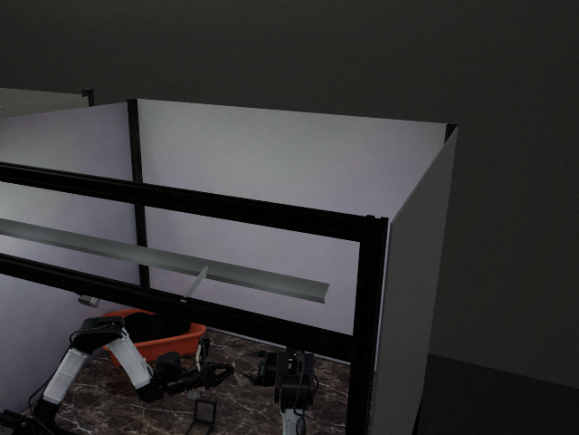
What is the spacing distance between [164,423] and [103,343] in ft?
1.24

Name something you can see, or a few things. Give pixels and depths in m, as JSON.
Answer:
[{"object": "black brooch case", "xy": [204, 408], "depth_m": 1.660}]

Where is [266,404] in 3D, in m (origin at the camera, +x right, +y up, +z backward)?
(-0.078, -0.633, -1.767)

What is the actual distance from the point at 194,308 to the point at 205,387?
2.578ft

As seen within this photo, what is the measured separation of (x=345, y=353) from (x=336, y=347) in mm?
18

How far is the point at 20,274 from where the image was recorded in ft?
3.35

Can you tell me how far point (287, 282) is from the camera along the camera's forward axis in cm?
91.2

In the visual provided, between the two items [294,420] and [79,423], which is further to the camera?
[79,423]

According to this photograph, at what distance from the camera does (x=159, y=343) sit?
192.1cm

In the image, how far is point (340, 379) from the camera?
191.2cm

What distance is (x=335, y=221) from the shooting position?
73.0 cm

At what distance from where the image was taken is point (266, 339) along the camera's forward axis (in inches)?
32.89

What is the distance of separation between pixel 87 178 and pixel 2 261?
0.30m

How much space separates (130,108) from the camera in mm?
2032

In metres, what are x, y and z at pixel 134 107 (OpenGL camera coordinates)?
(-0.606, 0.429, -2.036)

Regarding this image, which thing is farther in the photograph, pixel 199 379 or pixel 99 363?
pixel 99 363

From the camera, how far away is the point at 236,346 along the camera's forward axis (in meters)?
2.09
